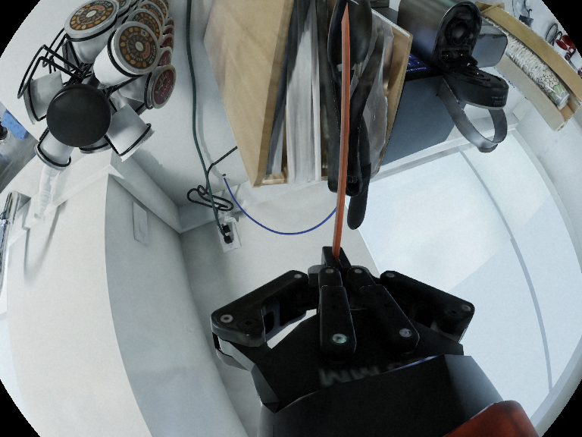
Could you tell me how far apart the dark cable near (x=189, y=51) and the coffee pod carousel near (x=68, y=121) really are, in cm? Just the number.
34.5
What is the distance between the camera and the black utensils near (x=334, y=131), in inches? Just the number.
7.8
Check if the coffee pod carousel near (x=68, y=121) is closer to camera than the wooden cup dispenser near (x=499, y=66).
yes
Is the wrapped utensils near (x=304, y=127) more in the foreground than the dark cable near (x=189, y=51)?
yes
